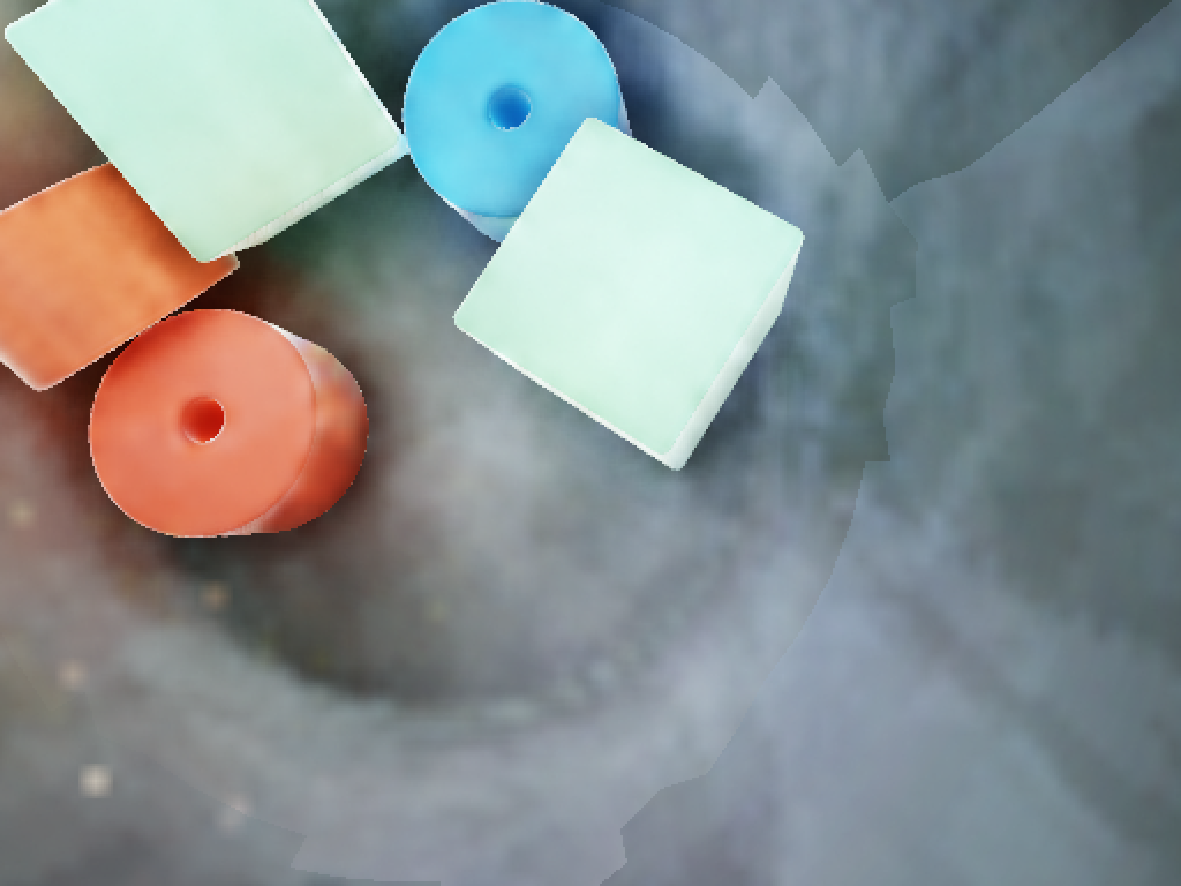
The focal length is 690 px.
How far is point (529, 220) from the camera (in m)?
0.084
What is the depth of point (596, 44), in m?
0.098
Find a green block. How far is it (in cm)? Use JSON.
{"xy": [683, 298], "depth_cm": 8.1}
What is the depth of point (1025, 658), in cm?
6.8
